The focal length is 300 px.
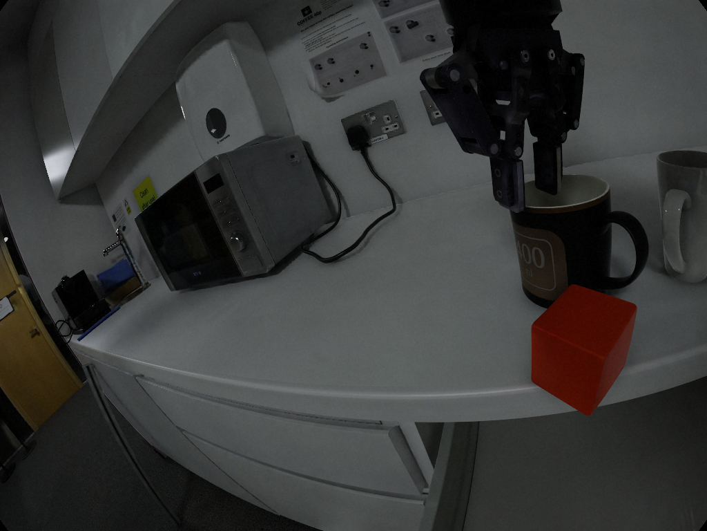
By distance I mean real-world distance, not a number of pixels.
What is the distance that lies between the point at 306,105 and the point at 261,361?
2.097ft

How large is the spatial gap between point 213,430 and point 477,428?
429mm

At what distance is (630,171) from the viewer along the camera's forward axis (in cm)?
38.3

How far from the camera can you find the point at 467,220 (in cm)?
46.4

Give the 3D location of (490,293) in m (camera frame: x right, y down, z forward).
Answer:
(0.132, 0.027, 0.268)

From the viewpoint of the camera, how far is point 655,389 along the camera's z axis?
0.396ft

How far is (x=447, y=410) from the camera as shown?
0.628ft

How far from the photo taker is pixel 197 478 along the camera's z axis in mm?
1123

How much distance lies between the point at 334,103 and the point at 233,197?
0.362 meters

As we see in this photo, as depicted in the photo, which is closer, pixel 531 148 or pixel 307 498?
pixel 307 498

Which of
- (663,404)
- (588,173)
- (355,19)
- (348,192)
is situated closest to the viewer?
(663,404)

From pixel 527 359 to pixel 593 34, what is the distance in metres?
0.721

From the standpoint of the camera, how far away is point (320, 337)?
312 mm

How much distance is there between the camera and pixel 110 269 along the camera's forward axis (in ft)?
4.076

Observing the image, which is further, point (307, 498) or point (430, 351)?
point (307, 498)

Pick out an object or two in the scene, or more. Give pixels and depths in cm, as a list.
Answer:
- drawer [217, 422]: 40.0 cm
- wall cupboard door [87, 89]: 56.1 cm
- silver microwave [272, 189]: 58.5 cm
- red cube [568, 331]: 12.6 cm

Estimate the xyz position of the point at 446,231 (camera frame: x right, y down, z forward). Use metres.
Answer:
(0.145, -0.052, 0.452)

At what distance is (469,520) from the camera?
0.224 meters
